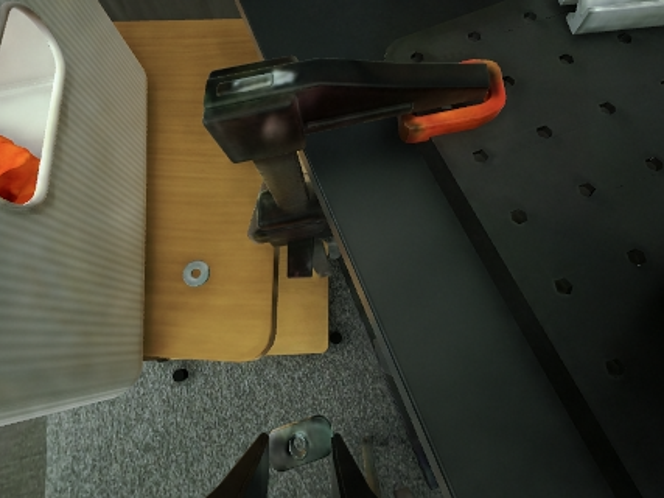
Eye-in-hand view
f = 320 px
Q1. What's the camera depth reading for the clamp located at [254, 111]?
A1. 0.090 m

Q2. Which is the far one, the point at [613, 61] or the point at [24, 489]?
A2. The point at [24, 489]

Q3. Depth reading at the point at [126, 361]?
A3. 0.189 m

